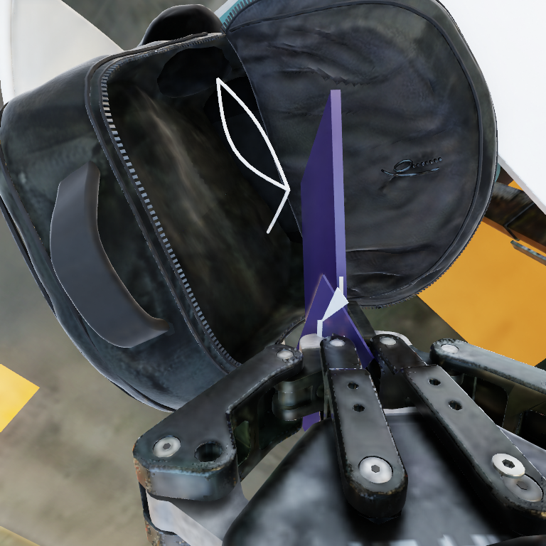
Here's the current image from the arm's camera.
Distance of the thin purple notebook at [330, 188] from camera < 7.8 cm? no
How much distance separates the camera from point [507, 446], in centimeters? 7.7 cm
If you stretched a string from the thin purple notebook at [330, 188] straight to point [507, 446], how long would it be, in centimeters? 11.5 cm
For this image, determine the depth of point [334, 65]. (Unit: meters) 0.307 m
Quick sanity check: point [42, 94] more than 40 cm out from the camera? no
